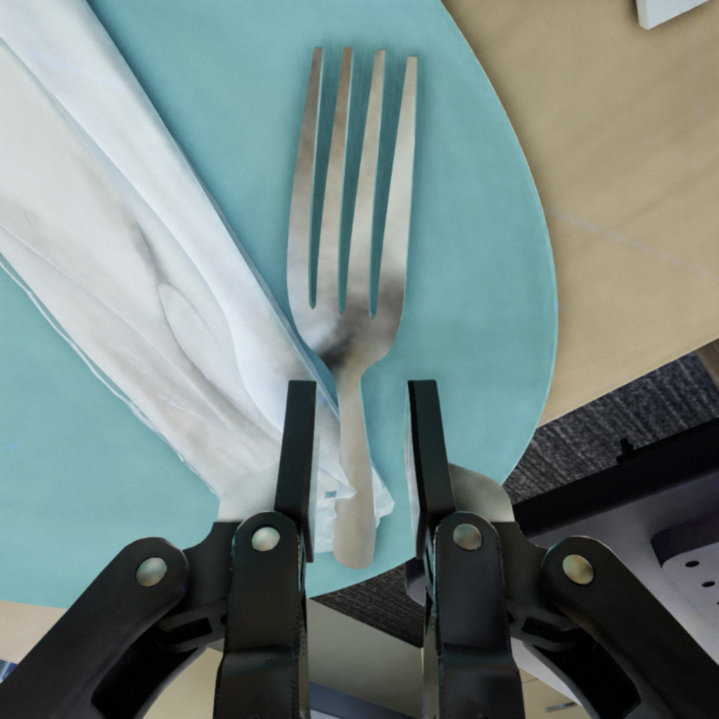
the surface at <568, 203> vs the surface at <168, 500> nearer:
The surface at <568, 203>
the fork at <340, 340> depth estimate:
116 millimetres
closer: the surface at <16, 335> or the surface at <718, 409>:
The surface at <16, 335>
the surface at <208, 222> camera depth:
115 millimetres
camera-to-surface at <49, 498> distance:
199 millimetres
